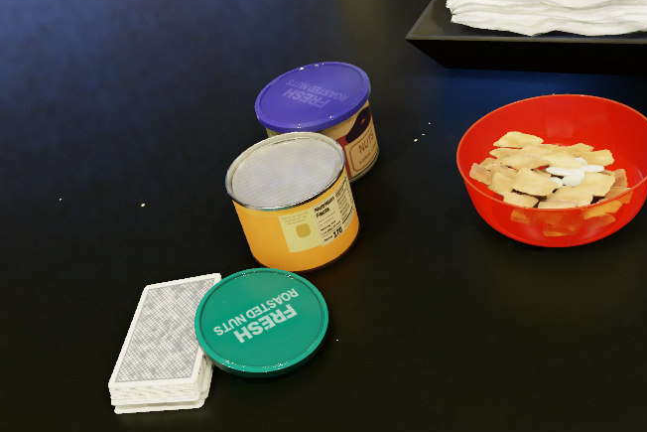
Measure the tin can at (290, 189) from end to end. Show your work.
True span ≈ 10.4 cm
Edge pixels: (273, 136), (318, 270)
Apparent span = √((318 − 273)² + (270 − 136)²) = 141 px
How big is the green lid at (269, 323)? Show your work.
True span ≈ 8.6 cm
Edge pixels: (194, 323), (328, 323)
Apparent span = 328 − 194 = 134 px
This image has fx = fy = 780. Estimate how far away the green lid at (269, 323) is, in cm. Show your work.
Distance = focal length × true span ÷ apparent span = 780 × 8.6 ÷ 134 = 50.1 cm
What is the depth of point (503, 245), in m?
0.512
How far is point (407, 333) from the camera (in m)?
0.480
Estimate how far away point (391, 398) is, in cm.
44.7
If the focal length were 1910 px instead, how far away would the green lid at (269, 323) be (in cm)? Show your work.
Distance = focal length × true span ÷ apparent span = 1910 × 8.6 ÷ 134 = 122.6 cm
